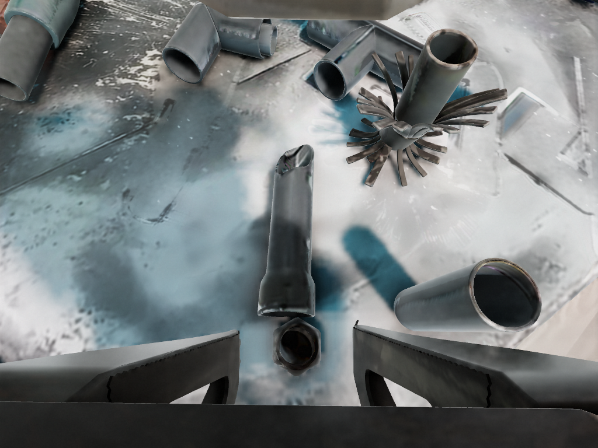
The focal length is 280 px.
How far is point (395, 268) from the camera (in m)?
0.158
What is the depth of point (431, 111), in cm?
13.3
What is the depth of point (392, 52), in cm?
18.3
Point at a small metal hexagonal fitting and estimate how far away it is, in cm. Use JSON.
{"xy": [302, 339], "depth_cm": 14.3}
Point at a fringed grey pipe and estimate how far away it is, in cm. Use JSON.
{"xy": [426, 107], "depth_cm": 13.2}
